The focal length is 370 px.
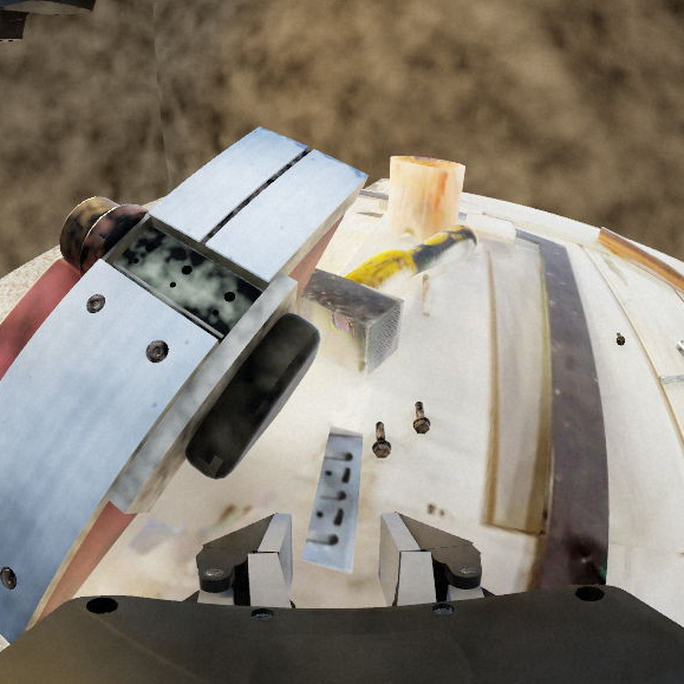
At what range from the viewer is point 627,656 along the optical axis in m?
0.021

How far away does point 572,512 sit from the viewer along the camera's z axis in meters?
0.164

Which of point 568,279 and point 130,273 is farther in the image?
point 568,279

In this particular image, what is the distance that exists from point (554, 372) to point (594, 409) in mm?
45

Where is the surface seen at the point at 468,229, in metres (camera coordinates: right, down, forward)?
(0.151, -0.136, 0.418)

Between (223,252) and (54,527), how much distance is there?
0.125 metres

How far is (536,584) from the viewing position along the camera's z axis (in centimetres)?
13.3

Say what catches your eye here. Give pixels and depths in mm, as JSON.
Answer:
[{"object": "whitish rectangular block", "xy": [501, 232], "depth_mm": 484}, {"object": "silvery metal plate", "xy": [336, 499], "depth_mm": 174}, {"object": "long flat bar", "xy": [578, 499], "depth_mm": 171}, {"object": "orange plastic container", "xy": [432, 189], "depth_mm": 406}]

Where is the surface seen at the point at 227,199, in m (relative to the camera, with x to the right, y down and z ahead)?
(-0.052, -0.067, 0.158)

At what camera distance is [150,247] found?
14.9 cm

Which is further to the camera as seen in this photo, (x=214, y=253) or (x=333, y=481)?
(x=333, y=481)

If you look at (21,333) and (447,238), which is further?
(447,238)

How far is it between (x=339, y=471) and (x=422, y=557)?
107 millimetres

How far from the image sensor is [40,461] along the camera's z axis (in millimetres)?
98

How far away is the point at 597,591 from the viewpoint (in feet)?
0.120

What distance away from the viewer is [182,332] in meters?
0.128

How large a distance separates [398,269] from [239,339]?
20.6 cm

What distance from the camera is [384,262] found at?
0.304 metres
